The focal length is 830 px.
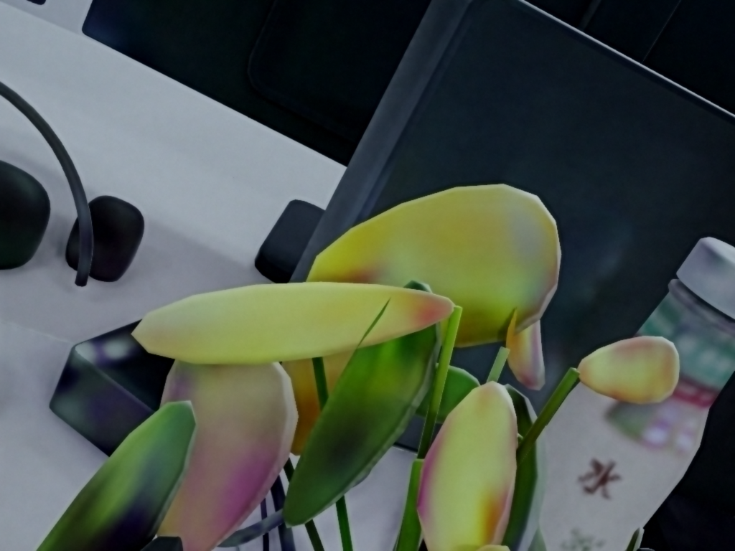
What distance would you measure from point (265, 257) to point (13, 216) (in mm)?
190

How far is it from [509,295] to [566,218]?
0.295m

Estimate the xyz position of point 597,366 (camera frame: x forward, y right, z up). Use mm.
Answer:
(111, 31, -12)

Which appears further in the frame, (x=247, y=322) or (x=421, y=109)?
(x=421, y=109)

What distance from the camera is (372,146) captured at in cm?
42.9

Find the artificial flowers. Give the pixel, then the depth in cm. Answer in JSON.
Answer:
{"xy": [482, 459], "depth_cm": 9.9}

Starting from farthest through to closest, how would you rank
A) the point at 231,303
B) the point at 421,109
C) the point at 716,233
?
the point at 716,233
the point at 421,109
the point at 231,303

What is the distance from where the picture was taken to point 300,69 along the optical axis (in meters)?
0.573

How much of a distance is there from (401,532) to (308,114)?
490mm

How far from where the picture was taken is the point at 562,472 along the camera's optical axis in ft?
1.130

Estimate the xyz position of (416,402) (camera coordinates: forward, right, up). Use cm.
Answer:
(12.1, 0.7, -1.8)

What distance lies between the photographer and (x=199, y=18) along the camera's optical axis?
58.0 cm

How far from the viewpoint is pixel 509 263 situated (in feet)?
0.442

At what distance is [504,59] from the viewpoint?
37.7 centimetres

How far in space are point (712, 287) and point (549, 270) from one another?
7.89 inches

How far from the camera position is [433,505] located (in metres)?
0.087

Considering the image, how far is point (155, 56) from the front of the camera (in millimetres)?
588
